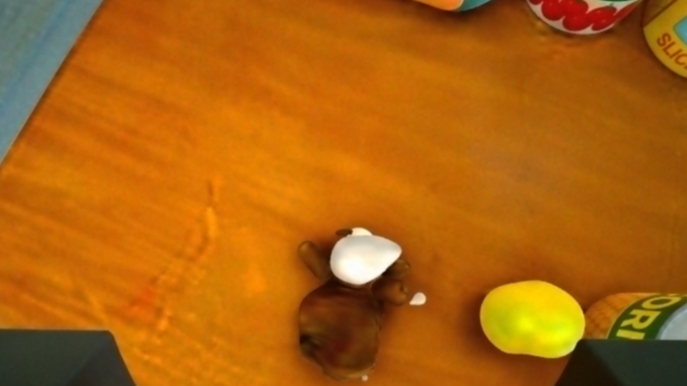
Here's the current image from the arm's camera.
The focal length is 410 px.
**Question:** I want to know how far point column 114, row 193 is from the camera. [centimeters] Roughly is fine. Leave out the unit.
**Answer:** 22

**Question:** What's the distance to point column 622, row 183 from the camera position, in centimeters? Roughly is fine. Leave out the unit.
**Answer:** 23

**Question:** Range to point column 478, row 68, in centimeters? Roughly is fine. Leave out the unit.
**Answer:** 24

